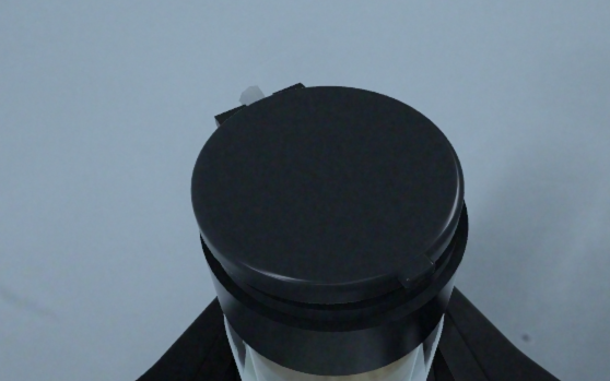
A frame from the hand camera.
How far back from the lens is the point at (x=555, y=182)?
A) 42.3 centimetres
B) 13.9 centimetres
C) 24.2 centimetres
C
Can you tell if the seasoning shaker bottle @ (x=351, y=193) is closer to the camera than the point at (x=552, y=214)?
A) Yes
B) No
A
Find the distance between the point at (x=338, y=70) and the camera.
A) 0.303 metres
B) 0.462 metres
A
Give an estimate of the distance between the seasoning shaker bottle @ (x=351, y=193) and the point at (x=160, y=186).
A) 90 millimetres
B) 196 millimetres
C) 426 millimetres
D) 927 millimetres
B
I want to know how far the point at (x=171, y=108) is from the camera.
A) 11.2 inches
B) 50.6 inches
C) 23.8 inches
A
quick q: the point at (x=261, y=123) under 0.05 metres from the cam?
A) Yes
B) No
B
